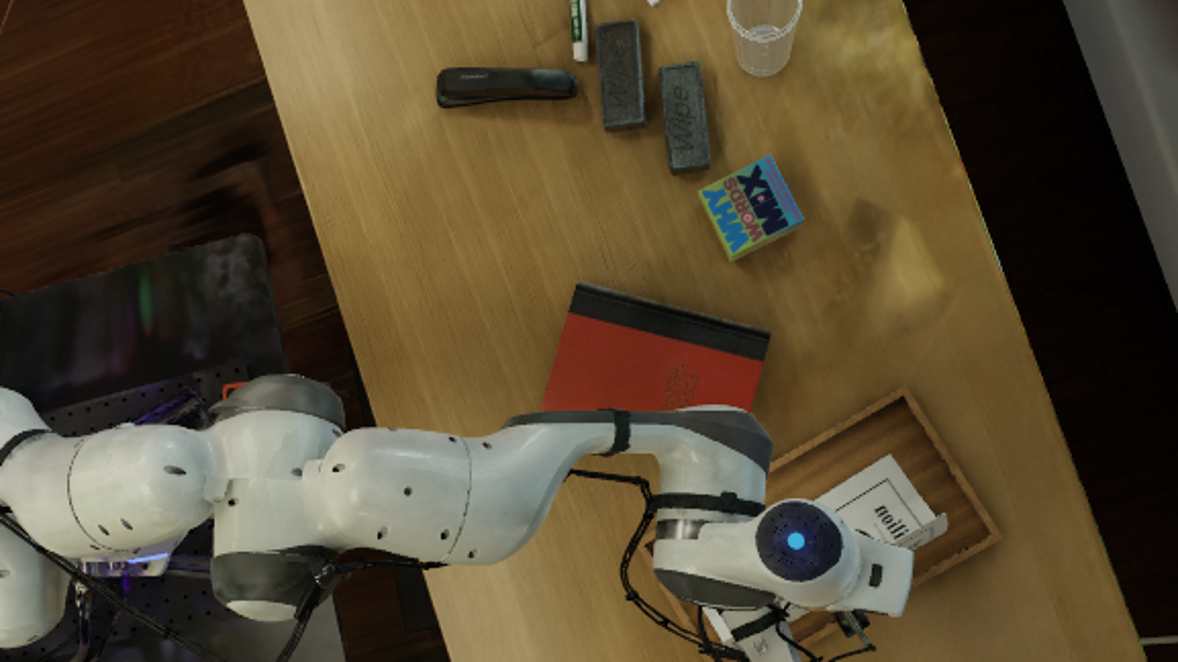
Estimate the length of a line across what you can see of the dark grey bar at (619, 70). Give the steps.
Physical span ≈ 13.4 cm
Opposite edges: (616, 20), (624, 130)
Span in the image = √((624 - 616)² + (130 - 20)²) = 110 px
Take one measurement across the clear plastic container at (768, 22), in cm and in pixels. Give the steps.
Physical span ≈ 6.7 cm
Opposite edges: (731, 22), (796, 22)
Span in the image = 796 - 731 = 65 px
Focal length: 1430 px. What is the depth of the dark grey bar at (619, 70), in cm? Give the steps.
Depth = focal length · physical span / span in the image = 1430 · 13.4 / 110 = 174.2 cm
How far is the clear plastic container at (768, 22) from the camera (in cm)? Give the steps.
Depth = focal length · physical span / span in the image = 1430 · 6.7 / 65 = 147.4 cm
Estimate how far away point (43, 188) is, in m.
2.745
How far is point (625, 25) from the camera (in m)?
1.722
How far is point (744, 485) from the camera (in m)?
1.275
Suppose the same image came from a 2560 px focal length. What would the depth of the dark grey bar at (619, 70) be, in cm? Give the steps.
Depth = focal length · physical span / span in the image = 2560 · 13.4 / 110 = 311.9 cm
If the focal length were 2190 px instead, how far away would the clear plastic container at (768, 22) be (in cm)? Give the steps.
Depth = focal length · physical span / span in the image = 2190 · 6.7 / 65 = 225.7 cm
